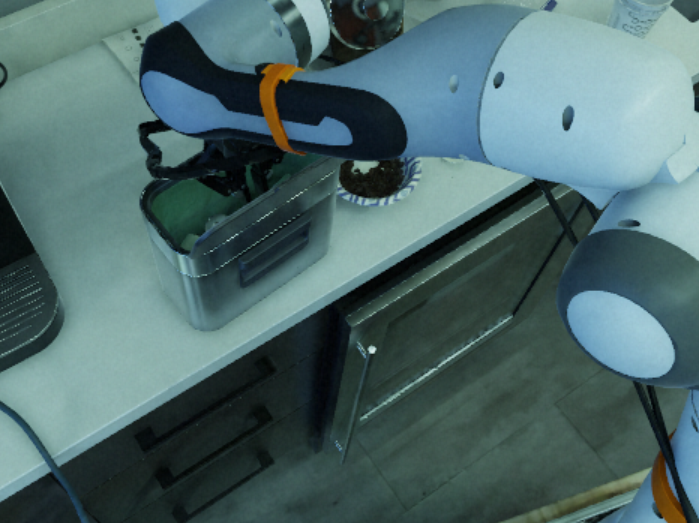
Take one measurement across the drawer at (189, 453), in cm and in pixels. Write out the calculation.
Real size ≈ 44.3 cm
Edges: (93, 514), (320, 372)
Size in pixels = sqrt((320 - 93)^2 + (514 - 372)^2) = 268 px
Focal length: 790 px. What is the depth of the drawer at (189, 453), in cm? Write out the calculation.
Distance = focal length * real size / size in pixels = 790 * 44.3 / 268 = 130.6 cm
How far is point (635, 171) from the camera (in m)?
0.479
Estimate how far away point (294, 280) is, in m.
1.115
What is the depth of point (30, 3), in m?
1.216
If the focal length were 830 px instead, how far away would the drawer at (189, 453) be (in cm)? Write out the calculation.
Distance = focal length * real size / size in pixels = 830 * 44.3 / 268 = 137.2 cm
